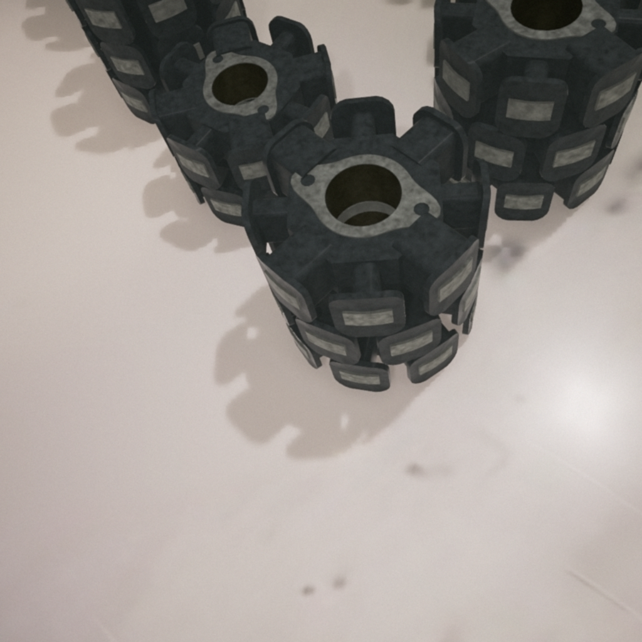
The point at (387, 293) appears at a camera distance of 0.185m.
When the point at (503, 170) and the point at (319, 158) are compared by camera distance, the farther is the point at (503, 170).
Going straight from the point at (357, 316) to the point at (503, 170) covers 0.103m.
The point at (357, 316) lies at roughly 0.194m from the camera.
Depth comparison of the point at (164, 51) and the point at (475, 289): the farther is the point at (164, 51).
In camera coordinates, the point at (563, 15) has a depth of 0.241m.
